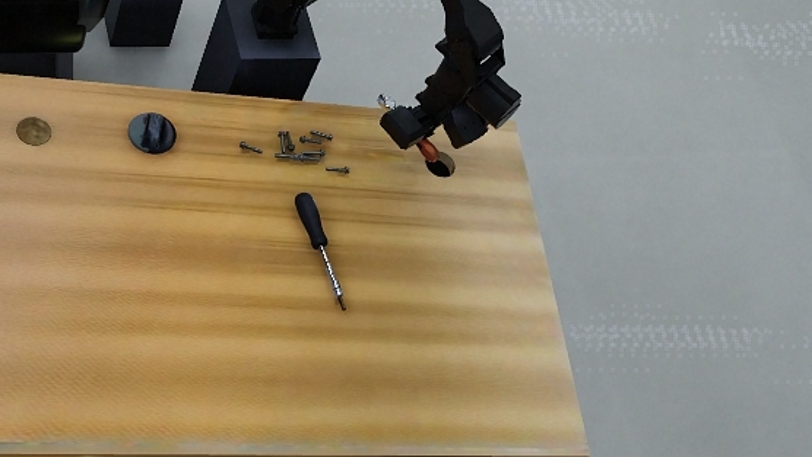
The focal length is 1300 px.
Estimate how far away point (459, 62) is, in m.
1.866
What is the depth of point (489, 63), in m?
1.892
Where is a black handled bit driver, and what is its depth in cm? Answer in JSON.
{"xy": [317, 238], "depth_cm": 193.0}
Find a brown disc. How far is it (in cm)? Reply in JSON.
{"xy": [34, 133], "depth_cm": 190.1}
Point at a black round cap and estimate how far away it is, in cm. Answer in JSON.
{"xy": [145, 129], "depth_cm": 194.7}
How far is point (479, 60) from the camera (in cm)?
185.5
